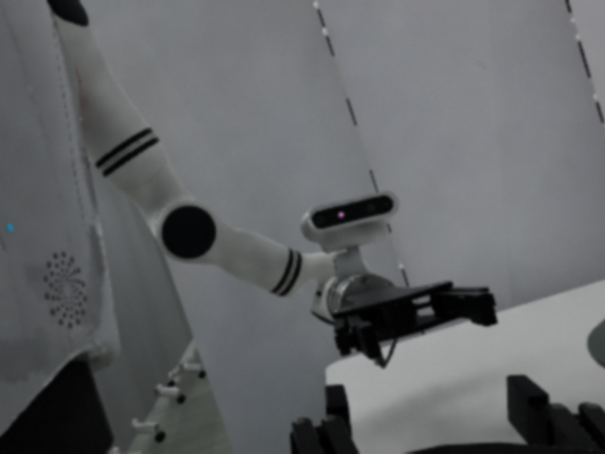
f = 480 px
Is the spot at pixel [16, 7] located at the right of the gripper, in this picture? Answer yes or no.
No
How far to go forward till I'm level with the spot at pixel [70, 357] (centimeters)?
5.7
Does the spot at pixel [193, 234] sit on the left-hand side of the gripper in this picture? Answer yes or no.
Yes
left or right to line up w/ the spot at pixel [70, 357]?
left
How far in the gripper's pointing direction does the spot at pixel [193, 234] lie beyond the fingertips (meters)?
0.313
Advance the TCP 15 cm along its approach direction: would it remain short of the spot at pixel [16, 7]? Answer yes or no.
No
